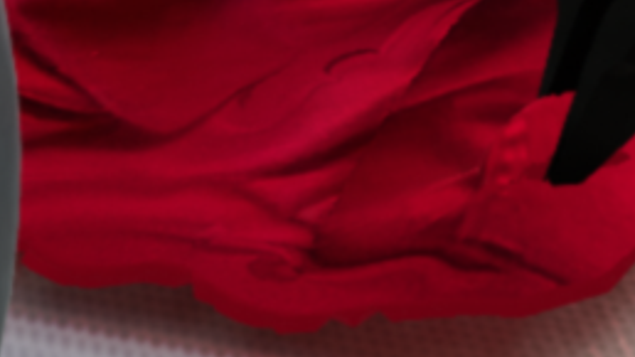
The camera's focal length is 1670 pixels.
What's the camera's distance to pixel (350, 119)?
Roughly 39.6 cm.
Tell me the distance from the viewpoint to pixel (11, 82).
Roughly 26.0 cm.
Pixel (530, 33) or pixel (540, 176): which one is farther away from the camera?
Pixel (530, 33).
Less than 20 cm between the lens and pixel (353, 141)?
No.
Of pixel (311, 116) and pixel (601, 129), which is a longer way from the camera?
Pixel (311, 116).
